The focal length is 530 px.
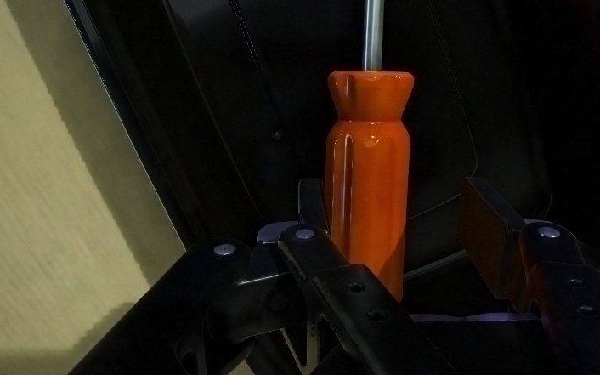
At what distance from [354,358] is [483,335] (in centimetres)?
2.5

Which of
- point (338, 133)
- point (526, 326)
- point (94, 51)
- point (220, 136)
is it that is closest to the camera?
point (526, 326)

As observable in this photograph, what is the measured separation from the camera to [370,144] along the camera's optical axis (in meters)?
0.171

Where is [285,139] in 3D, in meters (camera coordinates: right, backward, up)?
(-0.006, -0.200, 0.018)

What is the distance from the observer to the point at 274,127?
199 mm

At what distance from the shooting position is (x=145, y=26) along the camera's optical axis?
0.171 metres

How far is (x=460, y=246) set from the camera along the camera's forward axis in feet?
0.701

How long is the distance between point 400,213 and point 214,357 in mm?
86

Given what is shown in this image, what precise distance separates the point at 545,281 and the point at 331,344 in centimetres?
4.2

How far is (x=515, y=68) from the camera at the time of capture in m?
0.197

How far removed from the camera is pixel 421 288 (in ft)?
0.684

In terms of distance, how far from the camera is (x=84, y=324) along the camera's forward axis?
215mm

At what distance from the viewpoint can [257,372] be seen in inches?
6.89

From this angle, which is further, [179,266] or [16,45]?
[16,45]

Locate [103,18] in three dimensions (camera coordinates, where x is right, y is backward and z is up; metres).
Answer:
(-0.056, -0.150, 0.048)

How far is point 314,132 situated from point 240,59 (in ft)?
0.123
